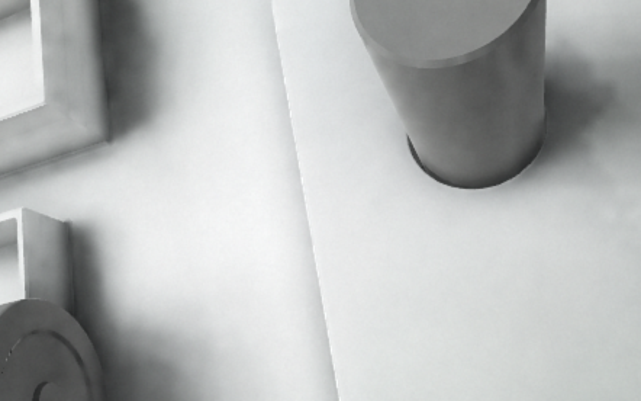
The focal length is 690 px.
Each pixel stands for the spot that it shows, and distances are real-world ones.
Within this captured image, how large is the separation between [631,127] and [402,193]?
0.090 feet

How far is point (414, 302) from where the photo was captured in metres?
0.092

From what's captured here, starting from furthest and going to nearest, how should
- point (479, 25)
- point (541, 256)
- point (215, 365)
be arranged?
point (215, 365)
point (541, 256)
point (479, 25)

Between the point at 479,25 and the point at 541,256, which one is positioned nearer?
the point at 479,25

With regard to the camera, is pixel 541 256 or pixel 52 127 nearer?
pixel 541 256

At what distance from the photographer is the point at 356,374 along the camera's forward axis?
0.091m

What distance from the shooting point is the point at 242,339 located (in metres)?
0.111

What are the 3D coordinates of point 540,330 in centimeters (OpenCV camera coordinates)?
(2.5, 1.6, 8.7)

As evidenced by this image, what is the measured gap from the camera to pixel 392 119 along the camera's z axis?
99 mm

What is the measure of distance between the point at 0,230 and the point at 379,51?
8.6 centimetres

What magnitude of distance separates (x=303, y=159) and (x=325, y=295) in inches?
0.79

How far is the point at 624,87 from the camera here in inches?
3.63

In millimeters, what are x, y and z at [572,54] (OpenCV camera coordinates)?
(31, -18, 95)

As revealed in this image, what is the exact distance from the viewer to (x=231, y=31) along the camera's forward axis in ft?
0.414

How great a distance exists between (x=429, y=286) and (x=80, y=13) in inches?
3.31

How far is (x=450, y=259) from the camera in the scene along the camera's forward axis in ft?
0.302

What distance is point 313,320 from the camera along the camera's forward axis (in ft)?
0.356
